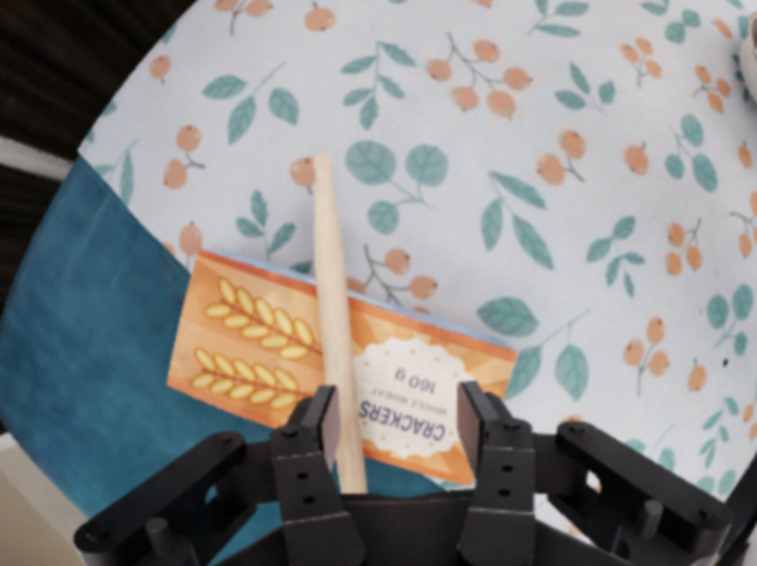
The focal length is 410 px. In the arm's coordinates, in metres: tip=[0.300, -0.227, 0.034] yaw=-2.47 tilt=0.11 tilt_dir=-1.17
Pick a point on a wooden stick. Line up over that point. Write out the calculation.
Wooden stick: pixel (330, 330)
Spot straight below the gripper: (391, 367)
Error right in the image ~ -0.031 m
Error up in the image ~ 0.024 m
Image right, in the arm's axes = (cos(yaw), sin(yaw)) = (cos(-2.47), sin(-2.47)) = (-0.783, -0.622)
Image up, in the arm's axes = (-sin(yaw), cos(yaw)) = (0.622, -0.783)
Move = error right * image right + error up * image up = -0.031 * (-0.783, -0.622) + 0.024 * (0.622, -0.783) = (0.039, 0.000) m
Target = tip + move = (0.300, -0.227) + (0.039, 0.000) = (0.339, -0.227) m
Distance to move = sqrt(0.039**2 + 0.000**2) = 0.039 m
Lined up before moving (within 0.02 m)? 0.039 >= 0.02, so no
